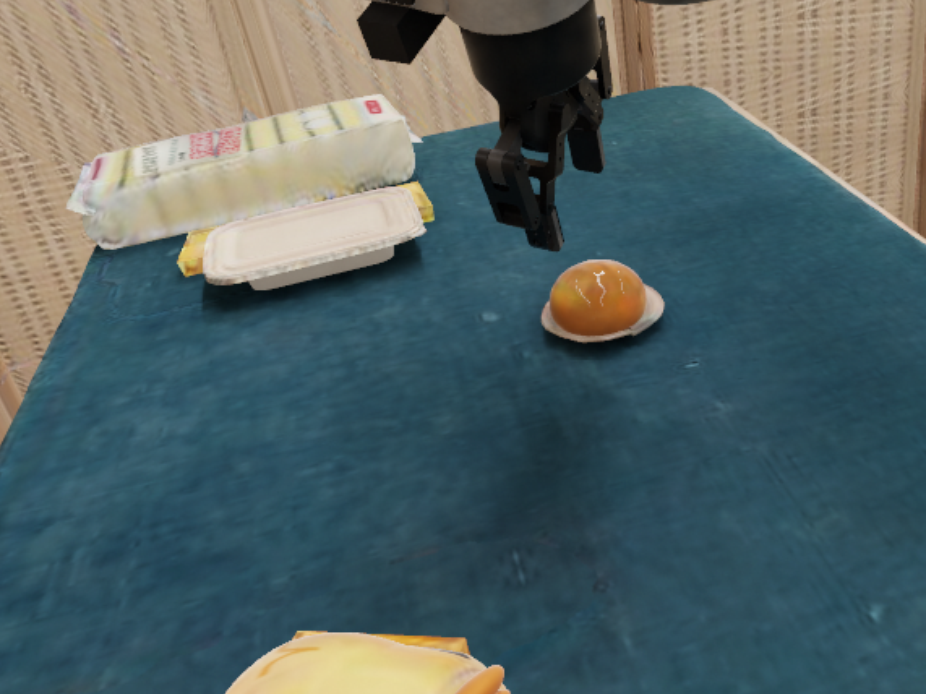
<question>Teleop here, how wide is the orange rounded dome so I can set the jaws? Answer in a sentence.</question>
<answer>The orange rounded dome is roughly 8.5 centimetres across.</answer>
